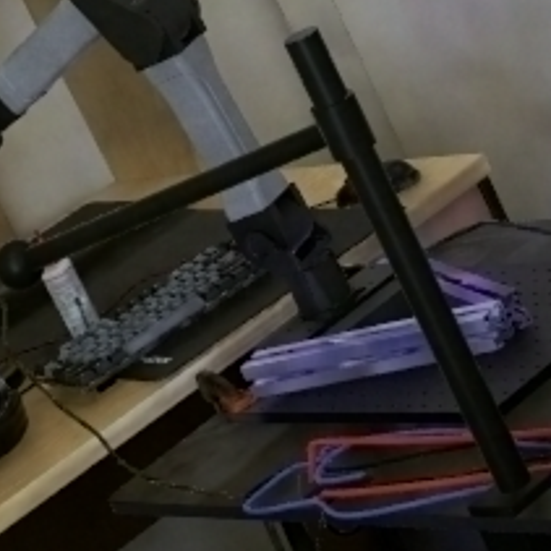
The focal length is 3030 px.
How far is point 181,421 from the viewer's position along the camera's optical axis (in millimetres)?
4386

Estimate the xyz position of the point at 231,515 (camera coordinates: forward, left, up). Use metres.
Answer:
(3.117, 0.046, -0.247)

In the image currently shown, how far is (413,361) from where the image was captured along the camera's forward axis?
318.2 centimetres

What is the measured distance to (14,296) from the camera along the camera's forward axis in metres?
4.042

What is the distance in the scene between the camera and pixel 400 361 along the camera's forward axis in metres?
3.191

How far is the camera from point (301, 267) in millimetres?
3308

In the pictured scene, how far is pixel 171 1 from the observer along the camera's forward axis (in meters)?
3.274

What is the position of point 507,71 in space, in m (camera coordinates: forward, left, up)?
(4.197, -0.320, 0.280)

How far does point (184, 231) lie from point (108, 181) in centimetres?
43.6

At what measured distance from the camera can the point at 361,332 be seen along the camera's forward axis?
3.235 m

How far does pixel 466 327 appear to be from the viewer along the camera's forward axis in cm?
312.4

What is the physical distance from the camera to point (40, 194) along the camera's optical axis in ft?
14.378

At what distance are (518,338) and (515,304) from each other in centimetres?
10.5

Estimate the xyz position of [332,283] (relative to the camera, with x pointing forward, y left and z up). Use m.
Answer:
(3.333, -0.063, -0.009)
